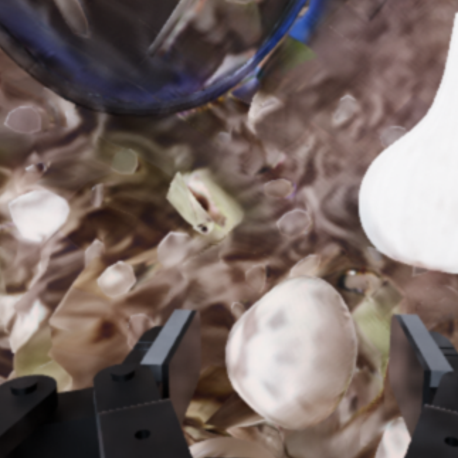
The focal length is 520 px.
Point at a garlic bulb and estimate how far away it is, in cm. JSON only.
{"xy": [289, 341], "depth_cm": 14.1}
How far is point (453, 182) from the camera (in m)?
0.136
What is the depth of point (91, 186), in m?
0.171
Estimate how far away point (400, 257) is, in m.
0.147
